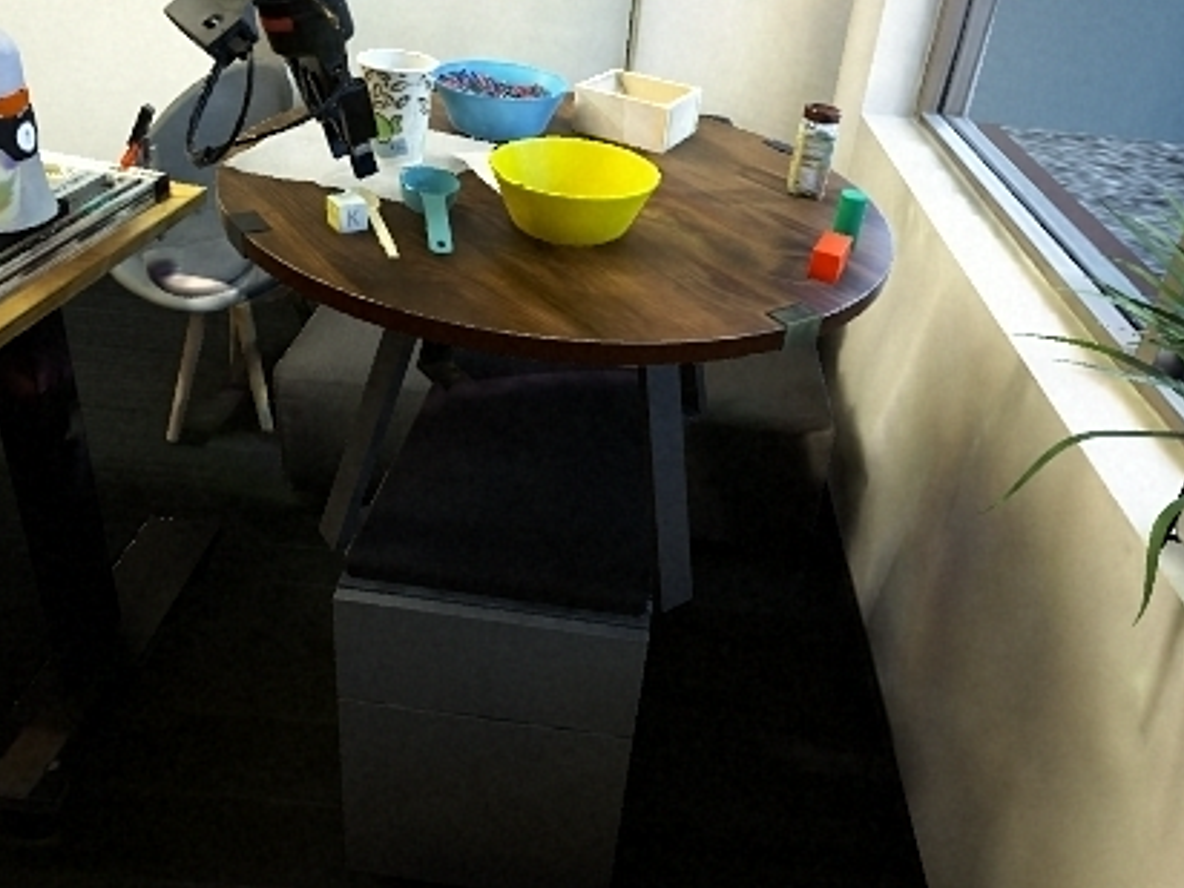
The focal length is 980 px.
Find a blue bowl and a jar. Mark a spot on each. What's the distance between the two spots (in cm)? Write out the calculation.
Blue bowl: pixel (507, 116), depth: about 121.0 cm
Jar: pixel (808, 182), depth: about 119.0 cm
Difference across the image: about 37.7 cm
Depth difference = 121.0 - 119.0 = 2.0 cm
Total distance = sqrt(difference across the image^2 + depth difference^2) = sqrt(37.7^2 + 2.0^2) = 37.8 cm
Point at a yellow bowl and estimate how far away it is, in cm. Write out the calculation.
Location: (550, 205)
Opposite edges: (502, 192), (649, 192)
Span in the image = 649 - 502 = 147 px
Actual span: about 14.4 cm
Distance = focal length * actual span / span in the image = 980 * 14.4 / 147 = 96.0 cm
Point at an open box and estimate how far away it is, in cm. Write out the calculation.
Location: (650, 107)
Opposite edges: (574, 96), (695, 124)
Span in the image = sqrt((695 - 574)^2 + (124 - 96)^2) = 124 px
Actual span: about 17.2 cm
Distance = focal length * actual span / span in the image = 980 * 17.2 / 124 = 135.9 cm
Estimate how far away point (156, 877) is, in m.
1.42
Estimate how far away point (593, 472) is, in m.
1.34
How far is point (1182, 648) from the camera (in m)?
0.93
